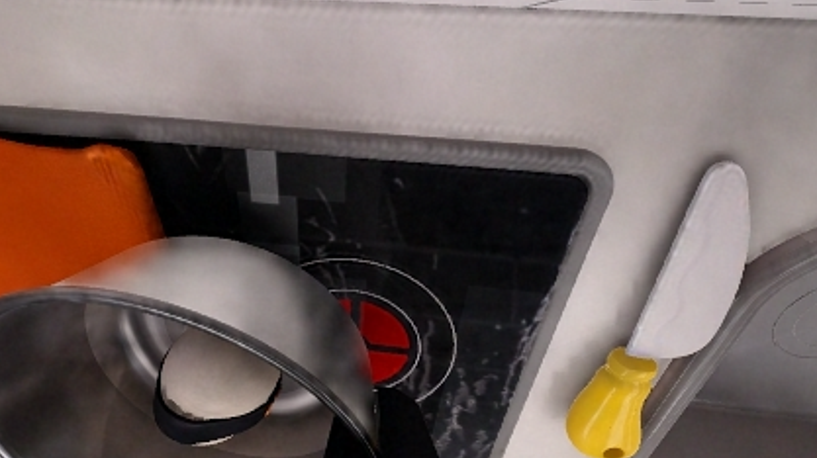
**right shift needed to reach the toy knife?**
yes

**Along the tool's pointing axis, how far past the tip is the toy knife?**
3.4 centimetres

